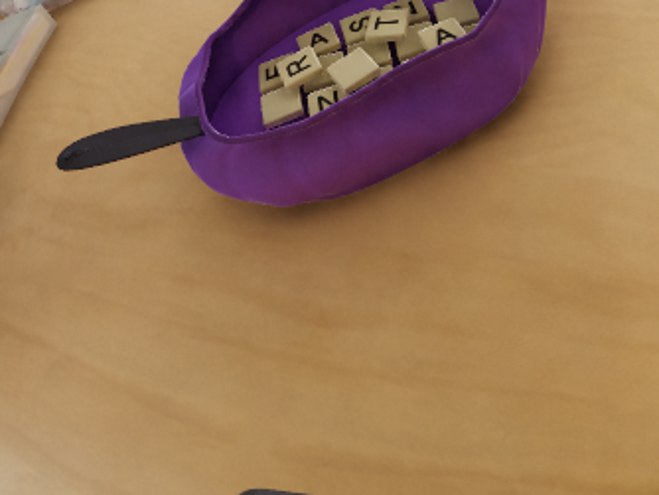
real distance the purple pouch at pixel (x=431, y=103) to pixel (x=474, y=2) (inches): 2.6
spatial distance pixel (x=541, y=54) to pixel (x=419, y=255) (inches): 4.7
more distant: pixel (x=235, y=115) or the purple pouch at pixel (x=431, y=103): pixel (x=235, y=115)
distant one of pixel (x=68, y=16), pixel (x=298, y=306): pixel (x=68, y=16)
